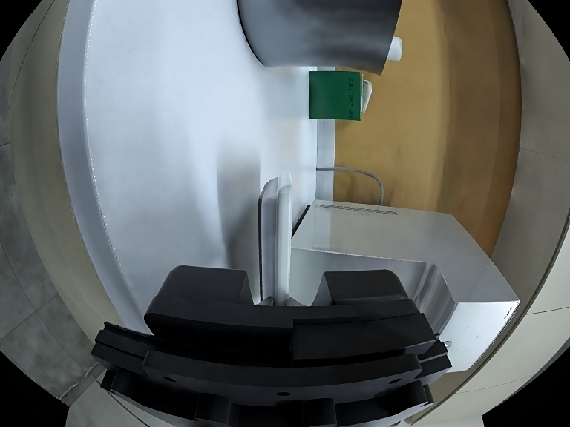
range to the spot at (185, 173) from gripper tips ... 4 in
L/R of the spot at (303, 152) w.r.t. gripper ... Right
the spot at (392, 267) forward distance from tips along the gripper's axis ... 5 in
the spot at (392, 267) left or right of hand ... Right
